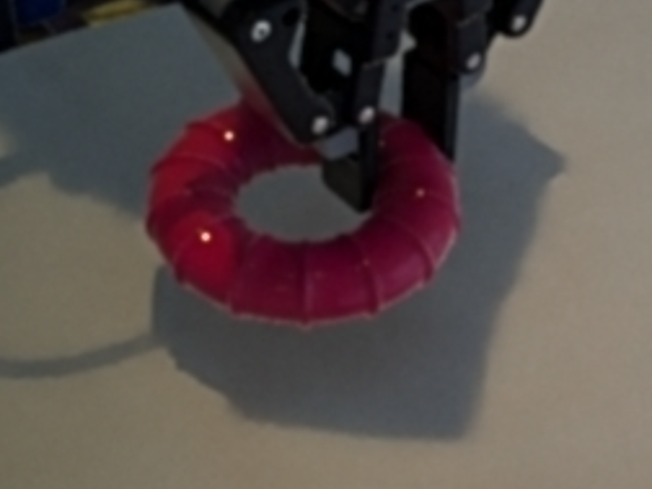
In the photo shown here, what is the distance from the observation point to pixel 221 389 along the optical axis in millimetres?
576

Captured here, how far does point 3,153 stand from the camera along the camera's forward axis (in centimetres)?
65.2

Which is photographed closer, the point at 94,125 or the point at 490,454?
the point at 490,454

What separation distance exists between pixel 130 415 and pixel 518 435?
118 millimetres

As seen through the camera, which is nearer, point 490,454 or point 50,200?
point 490,454

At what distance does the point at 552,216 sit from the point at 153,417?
0.516ft

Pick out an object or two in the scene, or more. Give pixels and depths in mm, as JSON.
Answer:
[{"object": "magenta toy", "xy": [412, 169], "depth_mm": 566}]

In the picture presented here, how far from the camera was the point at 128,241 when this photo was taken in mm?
622

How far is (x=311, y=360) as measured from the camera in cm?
58.4

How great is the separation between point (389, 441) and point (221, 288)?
0.07 meters

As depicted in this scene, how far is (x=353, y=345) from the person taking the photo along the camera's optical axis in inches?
23.18

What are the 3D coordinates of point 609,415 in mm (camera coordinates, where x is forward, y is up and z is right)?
(568, -53, 88)

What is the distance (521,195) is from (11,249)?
17.2cm

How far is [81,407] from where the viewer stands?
22.46 inches

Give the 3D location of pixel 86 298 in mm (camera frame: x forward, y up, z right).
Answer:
(603, -17, -76)

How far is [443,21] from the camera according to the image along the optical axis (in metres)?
0.56

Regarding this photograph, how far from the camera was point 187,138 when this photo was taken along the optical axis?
57.7cm
